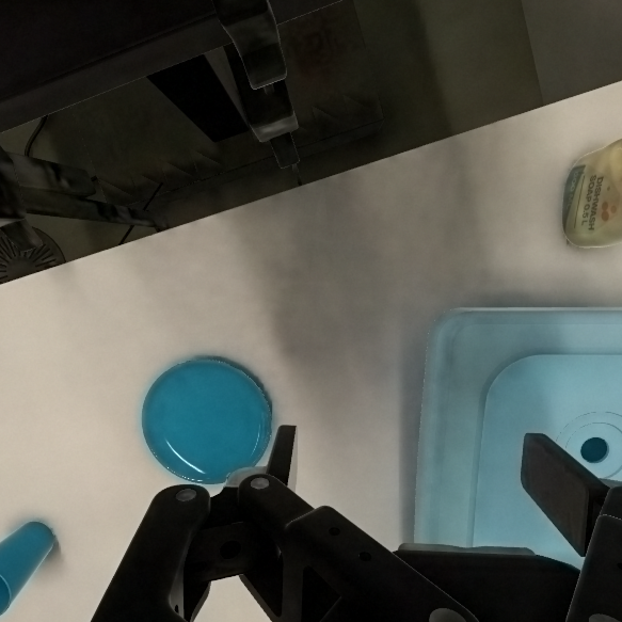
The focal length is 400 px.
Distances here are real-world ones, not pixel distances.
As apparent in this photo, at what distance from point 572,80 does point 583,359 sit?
772mm

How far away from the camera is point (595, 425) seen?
0.874 feet

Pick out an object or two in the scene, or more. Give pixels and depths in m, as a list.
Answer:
- small blue cup (16, 556): 0.296 m
- blue plate (201, 421): 0.310 m

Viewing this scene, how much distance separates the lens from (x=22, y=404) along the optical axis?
317mm

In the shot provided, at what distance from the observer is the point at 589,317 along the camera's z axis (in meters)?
0.194

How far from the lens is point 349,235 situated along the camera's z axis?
0.946ft

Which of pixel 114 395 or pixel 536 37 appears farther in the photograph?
pixel 536 37

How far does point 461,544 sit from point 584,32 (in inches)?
34.79

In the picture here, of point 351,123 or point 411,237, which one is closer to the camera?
point 411,237

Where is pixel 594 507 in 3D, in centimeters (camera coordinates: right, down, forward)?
(8.0, 5.5, 11.3)

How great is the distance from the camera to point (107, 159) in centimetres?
72.8

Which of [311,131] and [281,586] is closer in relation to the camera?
[281,586]

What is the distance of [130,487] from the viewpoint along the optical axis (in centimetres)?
32.5

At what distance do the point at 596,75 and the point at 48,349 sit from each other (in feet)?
3.034

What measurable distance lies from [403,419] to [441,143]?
203mm

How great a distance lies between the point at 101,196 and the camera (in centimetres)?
93.4

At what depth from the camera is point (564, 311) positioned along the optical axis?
0.198 meters

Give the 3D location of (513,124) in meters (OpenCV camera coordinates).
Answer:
(0.139, -0.128, 0.273)
